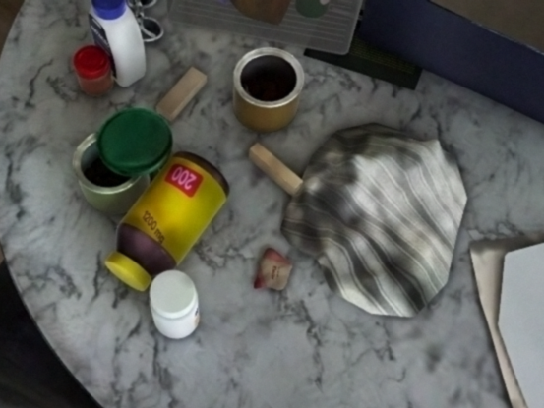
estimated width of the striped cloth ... 0.196 meters.
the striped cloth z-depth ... 0.844 meters.
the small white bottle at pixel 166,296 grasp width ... 0.051 meters.
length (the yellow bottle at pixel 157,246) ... 0.141 meters.
